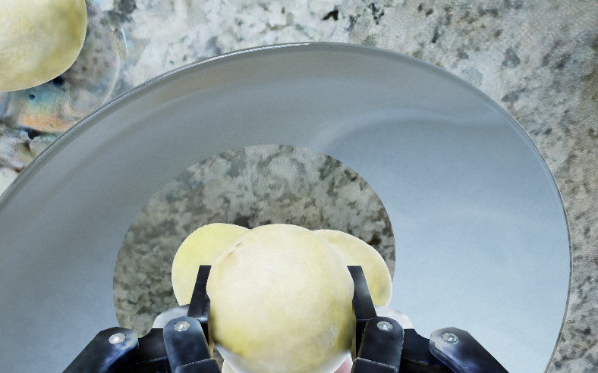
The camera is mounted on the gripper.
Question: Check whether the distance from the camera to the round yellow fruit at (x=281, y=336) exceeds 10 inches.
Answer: No

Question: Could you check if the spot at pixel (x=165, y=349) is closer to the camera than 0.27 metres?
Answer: Yes

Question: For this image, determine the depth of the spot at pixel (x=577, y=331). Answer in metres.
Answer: 0.421 metres

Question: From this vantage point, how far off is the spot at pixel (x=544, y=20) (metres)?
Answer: 0.306 metres

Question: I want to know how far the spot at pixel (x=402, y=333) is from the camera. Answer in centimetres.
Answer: 14.8 centimetres

